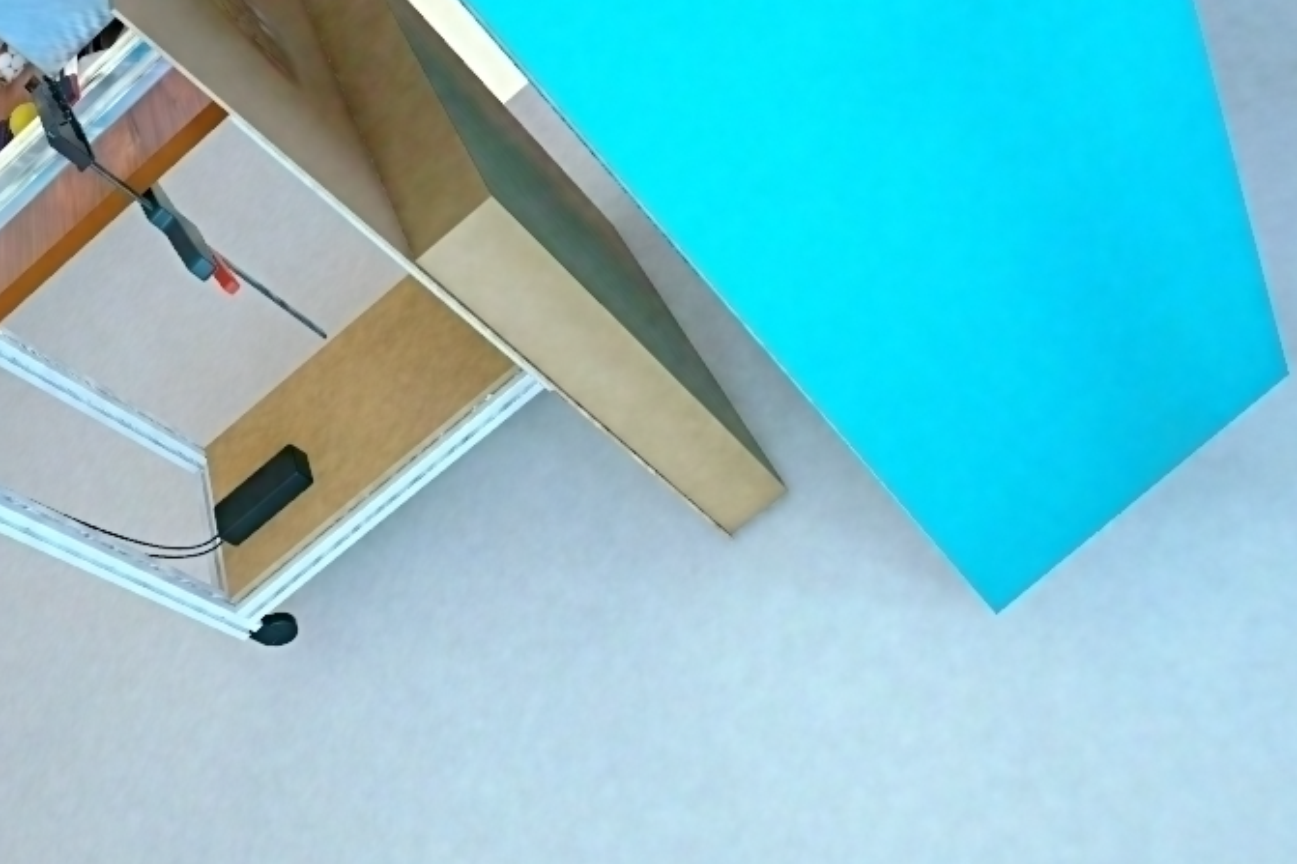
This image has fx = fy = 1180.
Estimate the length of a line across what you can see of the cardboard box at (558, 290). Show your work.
Real size ~ 76.2 cm
Edge pixels: (313, 21), (759, 512)
Size in pixels = sqrt((759 - 313)**2 + (512 - 21)**2) = 663 px
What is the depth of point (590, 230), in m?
1.505
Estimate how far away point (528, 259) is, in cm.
107.3
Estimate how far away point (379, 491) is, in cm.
165.5
